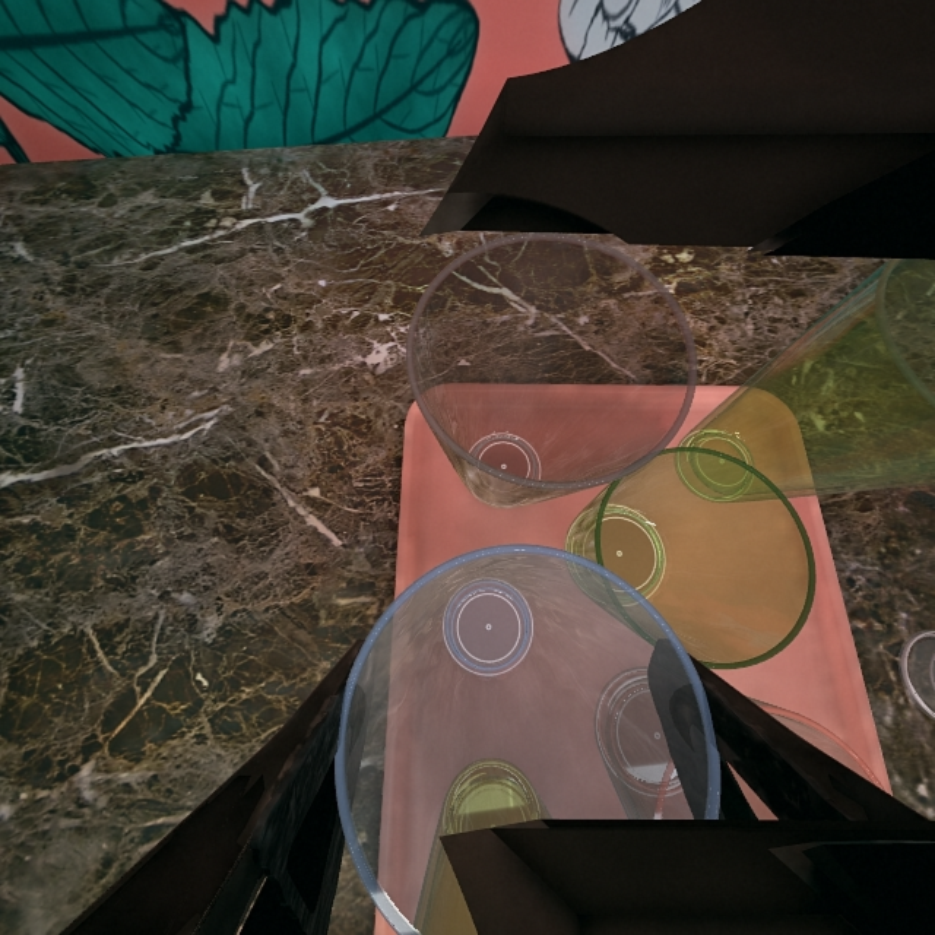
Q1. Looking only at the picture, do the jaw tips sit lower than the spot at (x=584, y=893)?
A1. no

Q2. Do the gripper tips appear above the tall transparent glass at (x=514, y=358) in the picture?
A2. no

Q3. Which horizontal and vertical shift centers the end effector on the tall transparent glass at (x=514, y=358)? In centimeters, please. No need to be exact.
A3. right 1, up 7

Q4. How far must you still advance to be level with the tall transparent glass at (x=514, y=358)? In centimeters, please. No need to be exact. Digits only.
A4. 10

